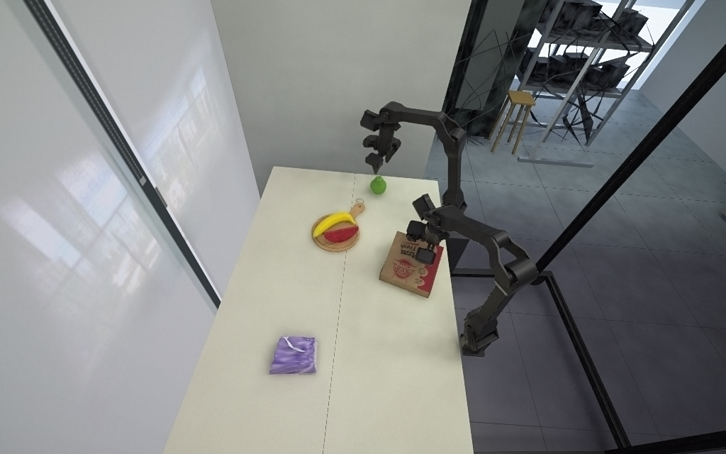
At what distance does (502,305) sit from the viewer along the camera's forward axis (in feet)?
2.575

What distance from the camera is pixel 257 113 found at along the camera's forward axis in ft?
5.265

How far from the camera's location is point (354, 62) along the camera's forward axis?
1.393 meters

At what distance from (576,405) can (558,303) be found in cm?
52.8

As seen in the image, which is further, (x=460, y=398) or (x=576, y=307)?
(x=576, y=307)

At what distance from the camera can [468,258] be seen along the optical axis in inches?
86.45

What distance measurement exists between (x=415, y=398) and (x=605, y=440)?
133.5 cm

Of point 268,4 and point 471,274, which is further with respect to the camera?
point 471,274

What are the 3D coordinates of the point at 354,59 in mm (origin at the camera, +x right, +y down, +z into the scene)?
(-36, -728, 1387)

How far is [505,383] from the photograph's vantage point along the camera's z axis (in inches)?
66.25

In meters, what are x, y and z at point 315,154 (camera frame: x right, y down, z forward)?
(-0.264, -0.407, 1.781)

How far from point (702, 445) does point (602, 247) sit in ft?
5.208

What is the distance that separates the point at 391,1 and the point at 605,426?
2.187m

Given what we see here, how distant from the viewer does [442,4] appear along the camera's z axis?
1.217 metres

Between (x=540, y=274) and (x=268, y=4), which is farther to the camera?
(x=540, y=274)

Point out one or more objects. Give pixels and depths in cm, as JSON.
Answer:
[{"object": "red watermelon slice", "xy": [334, 236], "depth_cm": 118.3}]

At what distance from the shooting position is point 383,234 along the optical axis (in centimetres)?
127.2

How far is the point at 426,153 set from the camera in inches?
68.55
